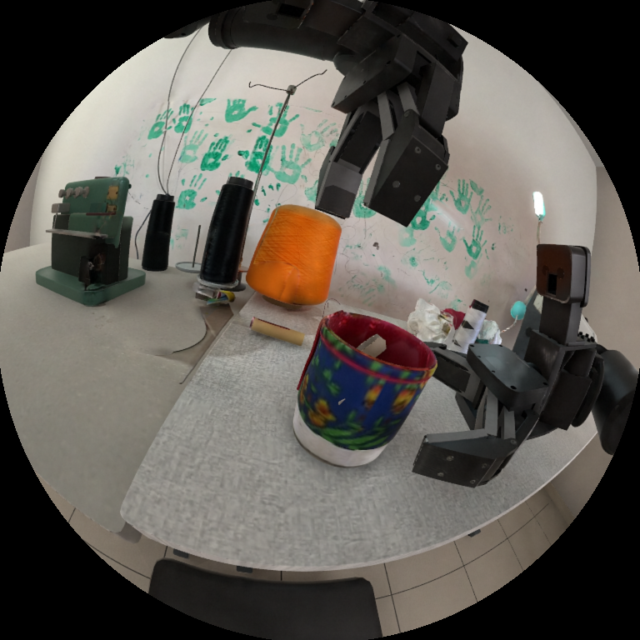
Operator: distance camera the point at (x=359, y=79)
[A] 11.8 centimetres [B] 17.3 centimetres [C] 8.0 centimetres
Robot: [C]
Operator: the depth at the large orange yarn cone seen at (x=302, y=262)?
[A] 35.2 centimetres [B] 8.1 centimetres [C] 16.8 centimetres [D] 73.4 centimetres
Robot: [A]
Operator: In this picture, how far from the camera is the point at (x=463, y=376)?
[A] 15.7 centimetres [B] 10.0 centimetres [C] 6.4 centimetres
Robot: [A]
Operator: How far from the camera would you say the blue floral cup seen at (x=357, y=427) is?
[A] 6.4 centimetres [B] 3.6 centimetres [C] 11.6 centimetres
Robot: [C]
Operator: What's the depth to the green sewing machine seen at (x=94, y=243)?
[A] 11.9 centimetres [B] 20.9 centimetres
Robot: [B]
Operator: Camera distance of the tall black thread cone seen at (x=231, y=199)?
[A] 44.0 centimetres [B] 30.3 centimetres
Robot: [B]
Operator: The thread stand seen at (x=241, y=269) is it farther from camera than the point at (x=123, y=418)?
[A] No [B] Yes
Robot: [B]
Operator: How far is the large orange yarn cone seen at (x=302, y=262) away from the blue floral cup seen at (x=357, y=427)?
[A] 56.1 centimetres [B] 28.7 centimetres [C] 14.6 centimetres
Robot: [B]
